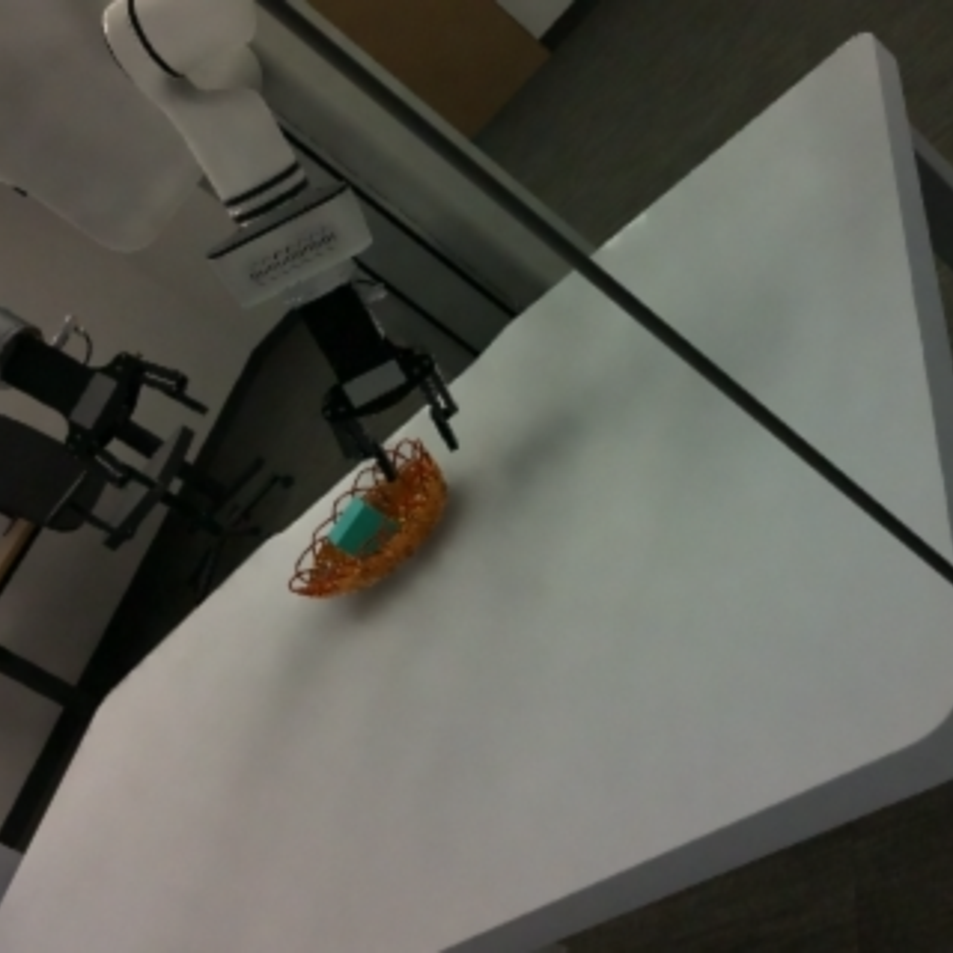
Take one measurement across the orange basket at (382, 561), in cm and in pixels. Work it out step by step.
Physical size ≈ 14.9 cm
Edge pixels: (303, 595), (437, 461)
Apparent size = √((437 - 303)² + (595 - 461)²) = 190 px
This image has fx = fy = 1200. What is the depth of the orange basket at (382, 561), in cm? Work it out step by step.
Depth = focal length × physical size / apparent size = 1200 × 14.9 / 190 = 94.1 cm
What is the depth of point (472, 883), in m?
0.578
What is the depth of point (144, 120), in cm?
109.1
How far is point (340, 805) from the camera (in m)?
0.751
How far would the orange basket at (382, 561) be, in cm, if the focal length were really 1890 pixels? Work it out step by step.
Depth = focal length × physical size / apparent size = 1890 × 14.9 / 190 = 148.2 cm
